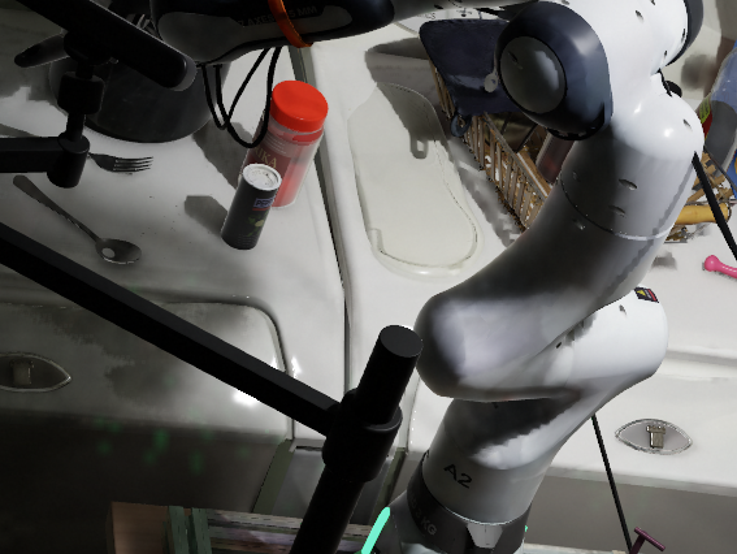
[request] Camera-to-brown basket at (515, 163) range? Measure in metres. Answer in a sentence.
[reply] In this image, the depth of the brown basket at (515, 163) is roughly 3.26m.
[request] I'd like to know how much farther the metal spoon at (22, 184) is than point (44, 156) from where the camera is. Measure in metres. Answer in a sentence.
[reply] The camera's distance to the metal spoon at (22, 184) is greater than its distance to point (44, 156) by 0.71m.
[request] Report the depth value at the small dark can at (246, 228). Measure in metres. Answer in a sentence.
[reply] The small dark can at (246, 228) has a depth from the camera of 3.16m.
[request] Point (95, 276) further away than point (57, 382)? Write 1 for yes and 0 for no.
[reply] 0
